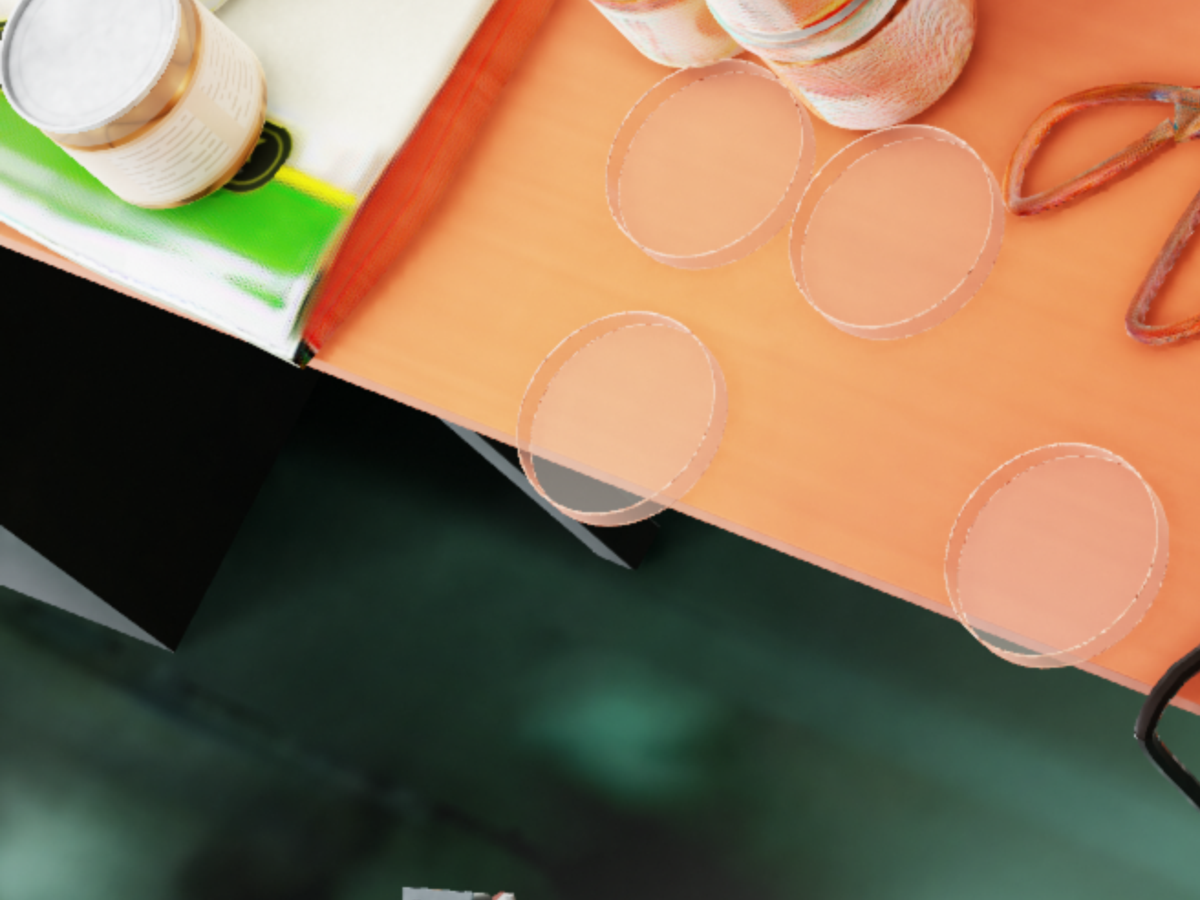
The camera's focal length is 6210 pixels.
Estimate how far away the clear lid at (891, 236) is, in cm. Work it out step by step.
Actual span ~ 8.7 cm
Edge pixels: (818, 310), (976, 152)
Span in pixels = sqrt((976 - 818)**2 + (310 - 152)**2) = 223 px
Distance = focal length * actual span / span in pixels = 6210 * 8.7 / 223 = 242.3 cm
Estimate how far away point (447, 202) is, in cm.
253.6
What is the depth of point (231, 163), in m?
2.543
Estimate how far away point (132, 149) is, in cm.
250.9
